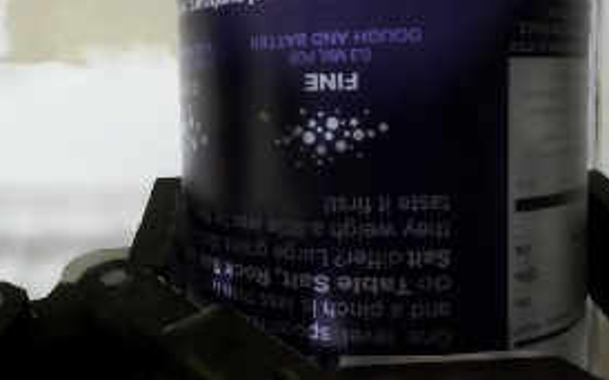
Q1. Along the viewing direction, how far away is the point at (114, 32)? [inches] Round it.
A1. roughly 15 in

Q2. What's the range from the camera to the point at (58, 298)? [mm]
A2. roughly 117 mm

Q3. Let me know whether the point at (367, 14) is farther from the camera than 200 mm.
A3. nope

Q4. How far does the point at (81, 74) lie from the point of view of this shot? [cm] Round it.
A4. roughly 39 cm

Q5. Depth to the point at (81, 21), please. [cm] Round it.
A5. roughly 38 cm

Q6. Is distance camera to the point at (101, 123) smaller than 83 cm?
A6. yep

